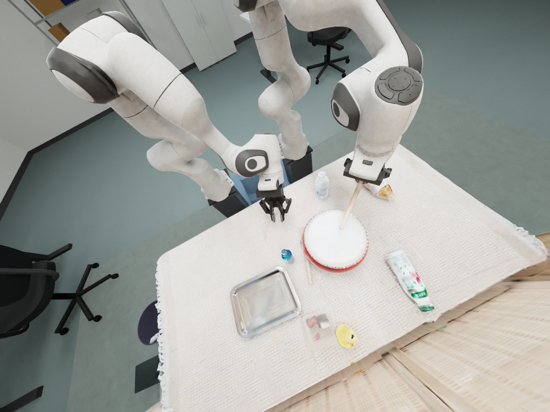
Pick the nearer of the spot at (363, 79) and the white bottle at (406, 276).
The spot at (363, 79).
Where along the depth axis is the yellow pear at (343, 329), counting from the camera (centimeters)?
52.1 cm.
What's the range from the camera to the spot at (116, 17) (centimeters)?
36.8 cm.
